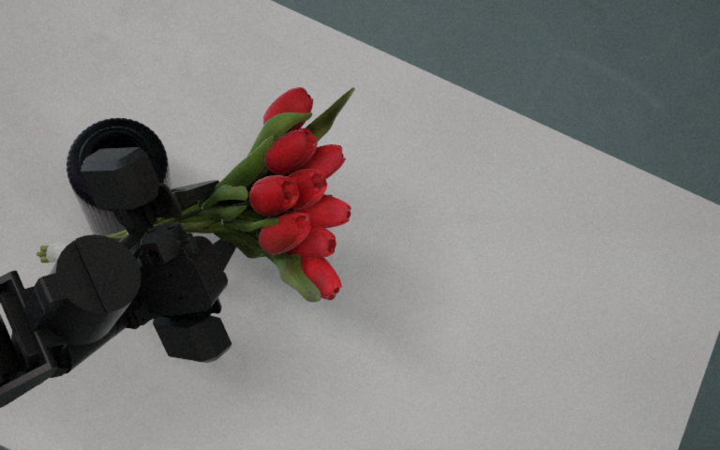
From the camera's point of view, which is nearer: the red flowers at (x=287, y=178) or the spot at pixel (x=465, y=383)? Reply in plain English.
Closer: the red flowers at (x=287, y=178)
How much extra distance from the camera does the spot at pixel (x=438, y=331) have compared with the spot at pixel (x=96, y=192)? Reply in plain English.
The gap is 35 centimetres.
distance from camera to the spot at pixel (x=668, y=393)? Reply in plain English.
The camera is 119 centimetres from the spot at pixel (x=668, y=393).
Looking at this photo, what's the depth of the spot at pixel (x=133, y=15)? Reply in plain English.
Depth: 126 centimetres.
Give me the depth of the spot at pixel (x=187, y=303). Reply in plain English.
The spot at pixel (x=187, y=303) sits about 80 centimetres away.
